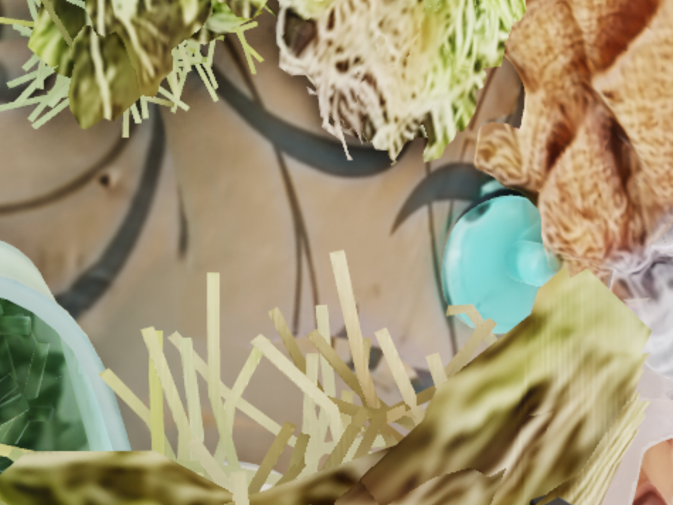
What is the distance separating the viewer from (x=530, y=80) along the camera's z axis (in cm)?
30.7

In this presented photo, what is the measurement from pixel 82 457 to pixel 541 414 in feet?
0.191

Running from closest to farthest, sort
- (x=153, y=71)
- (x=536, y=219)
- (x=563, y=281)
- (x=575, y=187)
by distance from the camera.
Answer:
(x=563, y=281), (x=153, y=71), (x=575, y=187), (x=536, y=219)

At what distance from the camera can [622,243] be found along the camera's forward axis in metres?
0.279

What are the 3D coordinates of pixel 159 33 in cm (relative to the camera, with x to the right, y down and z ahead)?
(-5.0, -6.2, 19.8)

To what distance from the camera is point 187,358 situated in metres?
0.096

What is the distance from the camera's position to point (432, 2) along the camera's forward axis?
24.1 centimetres

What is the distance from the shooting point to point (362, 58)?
252 mm

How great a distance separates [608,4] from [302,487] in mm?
269

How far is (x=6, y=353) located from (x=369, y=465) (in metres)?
0.156

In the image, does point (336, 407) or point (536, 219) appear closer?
point (336, 407)

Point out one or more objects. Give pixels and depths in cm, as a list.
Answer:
- mint green plastic container (9, 273): 15.8 cm

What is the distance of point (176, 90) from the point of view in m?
0.210

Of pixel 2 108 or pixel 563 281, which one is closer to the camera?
pixel 563 281

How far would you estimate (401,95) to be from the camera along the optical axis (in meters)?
0.263

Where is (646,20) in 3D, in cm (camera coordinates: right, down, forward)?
(12.6, -9.4, 28.0)

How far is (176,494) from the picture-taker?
0.076m

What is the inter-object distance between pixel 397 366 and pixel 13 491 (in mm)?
47
